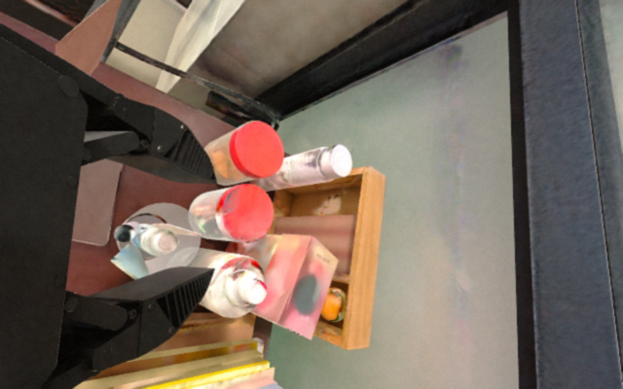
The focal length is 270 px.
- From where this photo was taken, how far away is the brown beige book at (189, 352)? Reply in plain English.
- The camera sees the brown beige book at (189, 352) at a depth of 0.282 meters.
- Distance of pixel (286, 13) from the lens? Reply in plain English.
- The scene depth at pixel (286, 13) is 0.477 meters.
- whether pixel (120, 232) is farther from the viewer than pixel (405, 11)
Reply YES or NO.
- NO
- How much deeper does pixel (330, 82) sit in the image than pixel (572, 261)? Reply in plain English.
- Compared with pixel (572, 261), pixel (330, 82) is farther from the lens by 0.387 meters.
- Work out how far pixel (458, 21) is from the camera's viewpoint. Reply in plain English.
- The estimated depth of pixel (458, 21) from the camera is 0.411 meters.
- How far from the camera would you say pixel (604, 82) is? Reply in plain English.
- Relative to the camera, pixel (604, 82) sits at a depth of 0.259 meters.
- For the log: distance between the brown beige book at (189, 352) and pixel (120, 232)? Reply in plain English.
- The distance separating the brown beige book at (189, 352) and pixel (120, 232) is roughly 0.145 meters.
